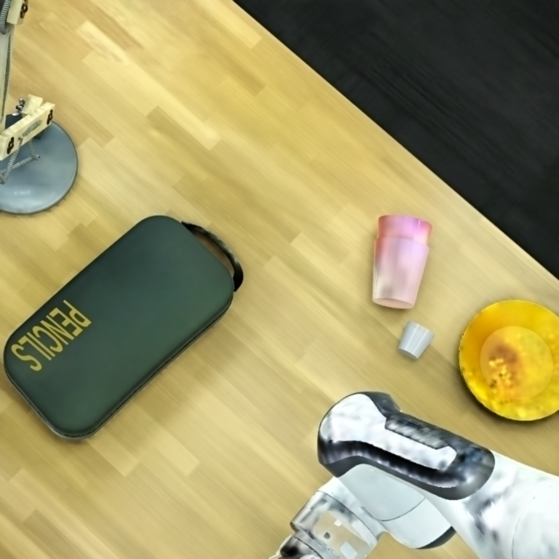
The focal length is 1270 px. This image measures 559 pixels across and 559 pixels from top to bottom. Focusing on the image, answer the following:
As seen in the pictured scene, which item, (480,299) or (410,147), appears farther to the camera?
(410,147)

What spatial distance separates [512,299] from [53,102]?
705mm

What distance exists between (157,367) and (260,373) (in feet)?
0.503

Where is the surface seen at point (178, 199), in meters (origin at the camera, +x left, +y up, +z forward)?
(0.141, 0.111, 1.777)

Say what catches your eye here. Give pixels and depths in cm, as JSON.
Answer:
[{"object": "pink cup", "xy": [386, 222], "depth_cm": 173.8}, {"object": "yellow plate", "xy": [496, 363], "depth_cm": 175.6}, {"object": "dark green pencil case", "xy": [183, 284], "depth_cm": 166.2}, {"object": "small grey cup", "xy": [407, 346], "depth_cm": 172.1}]

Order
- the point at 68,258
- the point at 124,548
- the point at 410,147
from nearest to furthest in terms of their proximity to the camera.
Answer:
the point at 124,548 < the point at 68,258 < the point at 410,147

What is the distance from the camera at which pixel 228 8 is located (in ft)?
6.152

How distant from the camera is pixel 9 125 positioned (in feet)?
5.806

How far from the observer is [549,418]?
1748mm

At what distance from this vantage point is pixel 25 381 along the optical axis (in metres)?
1.601

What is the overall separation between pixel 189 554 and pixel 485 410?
0.445 meters

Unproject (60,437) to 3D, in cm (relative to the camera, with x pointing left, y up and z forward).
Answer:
(28.6, -20.6, 166.0)

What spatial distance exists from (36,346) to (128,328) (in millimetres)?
119

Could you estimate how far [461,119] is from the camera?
2673 mm

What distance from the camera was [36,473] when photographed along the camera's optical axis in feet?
5.391

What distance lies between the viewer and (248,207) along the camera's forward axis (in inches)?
70.34

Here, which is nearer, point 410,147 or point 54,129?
point 54,129
